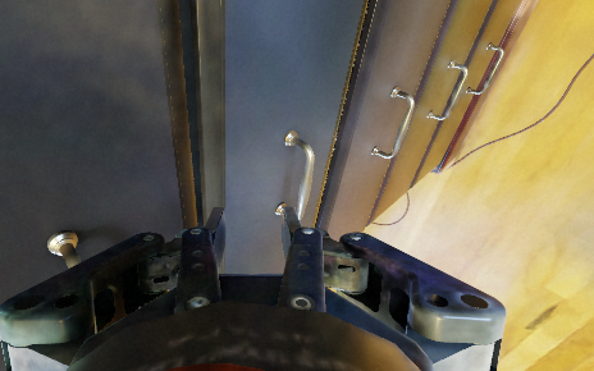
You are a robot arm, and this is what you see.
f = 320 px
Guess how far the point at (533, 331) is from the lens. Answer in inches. The depth is 46.0 in.
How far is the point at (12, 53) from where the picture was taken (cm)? Around 11.9 cm.
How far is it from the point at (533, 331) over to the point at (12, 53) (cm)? Roughly 147.0 cm.
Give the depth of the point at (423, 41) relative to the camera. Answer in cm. Estimated at 44.6 cm.
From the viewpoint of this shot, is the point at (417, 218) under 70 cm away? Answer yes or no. no
